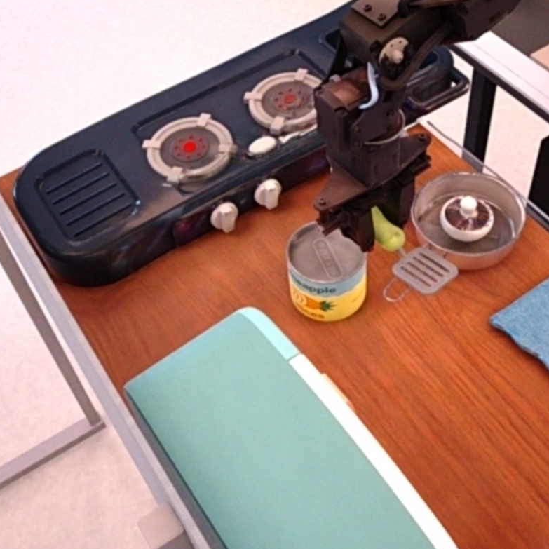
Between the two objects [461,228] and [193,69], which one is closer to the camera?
[461,228]

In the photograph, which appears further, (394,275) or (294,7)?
(294,7)

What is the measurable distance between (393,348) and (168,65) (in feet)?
5.02

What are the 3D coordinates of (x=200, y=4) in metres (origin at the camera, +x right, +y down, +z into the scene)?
(-0.199, -0.724, 2.196)

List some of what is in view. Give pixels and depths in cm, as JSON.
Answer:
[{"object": "dark blue toy stove", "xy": [232, 163], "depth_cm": 77.0}]

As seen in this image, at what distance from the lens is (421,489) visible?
24.10 inches

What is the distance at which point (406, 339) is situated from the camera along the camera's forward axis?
2.260ft

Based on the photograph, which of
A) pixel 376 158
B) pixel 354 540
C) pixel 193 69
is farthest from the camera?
pixel 193 69

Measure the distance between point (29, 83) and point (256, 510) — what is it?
71.56 inches

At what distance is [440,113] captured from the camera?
186.8 centimetres

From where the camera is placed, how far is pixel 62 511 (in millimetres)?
1381

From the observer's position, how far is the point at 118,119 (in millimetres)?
813

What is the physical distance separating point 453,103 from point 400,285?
49.82 inches

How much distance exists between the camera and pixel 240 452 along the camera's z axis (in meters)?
0.48

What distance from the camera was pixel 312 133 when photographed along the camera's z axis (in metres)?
0.78

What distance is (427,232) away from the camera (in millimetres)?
751

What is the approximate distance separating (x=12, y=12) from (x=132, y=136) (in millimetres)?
1671

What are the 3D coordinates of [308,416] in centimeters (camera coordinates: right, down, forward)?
(2.0, 8.2, 48.6)
